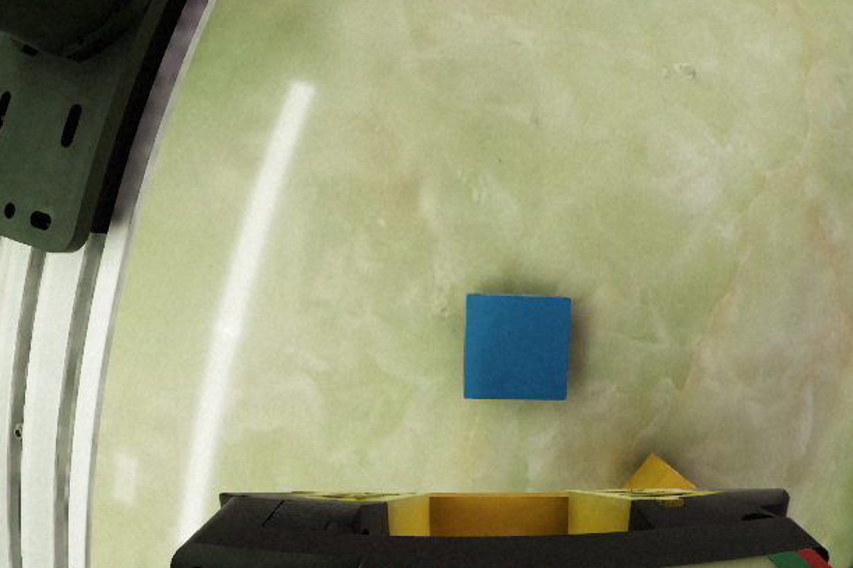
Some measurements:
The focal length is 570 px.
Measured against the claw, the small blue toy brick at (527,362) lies right.
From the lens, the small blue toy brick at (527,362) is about 17.3 centimeters away.
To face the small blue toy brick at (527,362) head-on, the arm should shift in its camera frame up.
